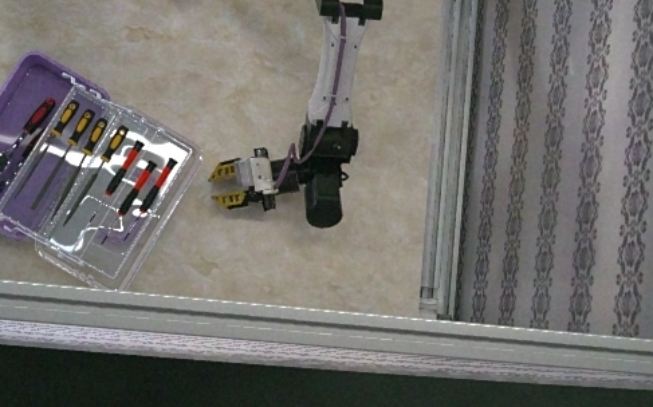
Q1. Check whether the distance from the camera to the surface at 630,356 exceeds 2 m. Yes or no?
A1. No

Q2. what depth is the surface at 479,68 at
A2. Around 1.94 m.

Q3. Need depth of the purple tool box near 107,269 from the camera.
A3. 1.65 m from the camera.

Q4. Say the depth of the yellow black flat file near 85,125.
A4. 1.68 m or so.

